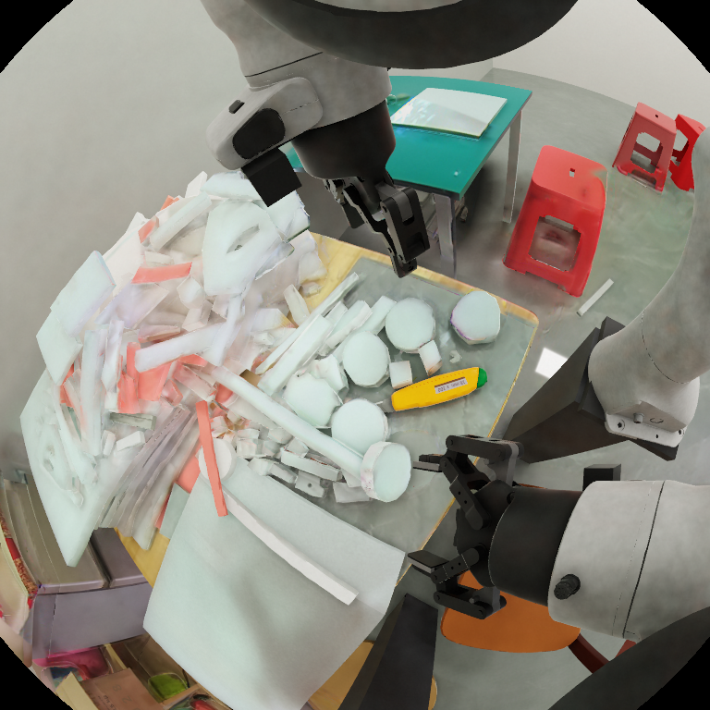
Input: Is the wide white foam sheet seen at [379, 560] in excess of 60 cm from the lens? Return a boolean.
Output: false
Input: What's the z-distance of the red plastic stool seen at [577, 204] from the camera?
Output: 81.2 cm
Input: Camera-to-long white foam rod seen at [276, 414] range?
Output: 42.9 cm
Input: What is the distance between the camera and the yellow utility knife seen at [459, 385]?
Output: 43.0 cm
Input: If you measured from the camera, would pixel [197, 156] or pixel [600, 554] be closer?
Output: pixel [600, 554]
Input: what depth is pixel [163, 268] at
Output: 41.6 cm
Input: What distance is pixel [263, 341] from the camera at?
Output: 50.0 cm
